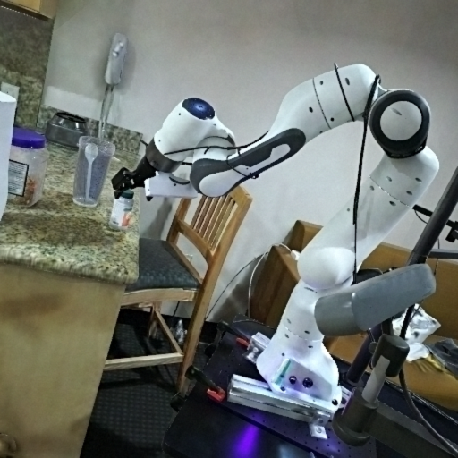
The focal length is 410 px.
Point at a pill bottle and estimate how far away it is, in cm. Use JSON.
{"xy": [115, 219], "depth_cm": 110.8}
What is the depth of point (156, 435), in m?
1.734
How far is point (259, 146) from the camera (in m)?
0.830
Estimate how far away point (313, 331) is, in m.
0.949
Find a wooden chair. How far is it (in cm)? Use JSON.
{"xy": [174, 280], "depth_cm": 170.7}
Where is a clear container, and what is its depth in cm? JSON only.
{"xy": [88, 195], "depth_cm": 117.1}
